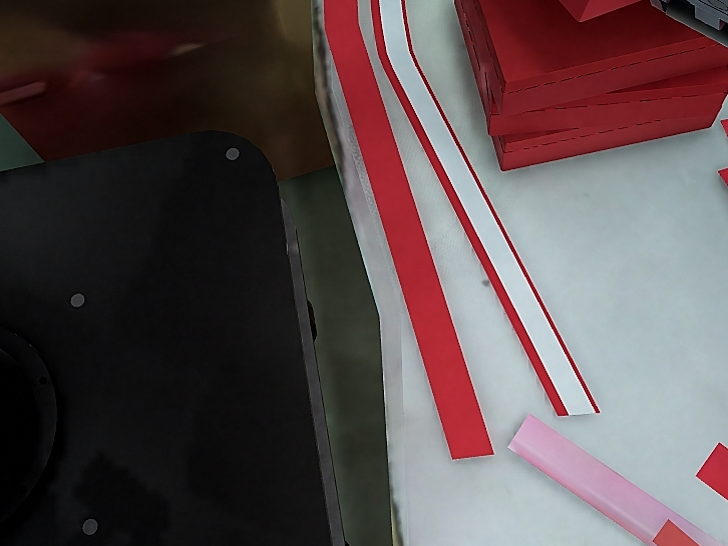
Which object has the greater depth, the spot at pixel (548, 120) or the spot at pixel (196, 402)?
spot at pixel (196, 402)

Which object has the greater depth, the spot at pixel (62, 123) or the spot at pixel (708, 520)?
spot at pixel (62, 123)

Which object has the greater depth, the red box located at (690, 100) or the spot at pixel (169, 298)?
spot at pixel (169, 298)

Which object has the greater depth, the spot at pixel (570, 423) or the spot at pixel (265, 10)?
spot at pixel (265, 10)

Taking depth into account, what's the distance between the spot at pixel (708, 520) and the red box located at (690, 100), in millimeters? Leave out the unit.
157

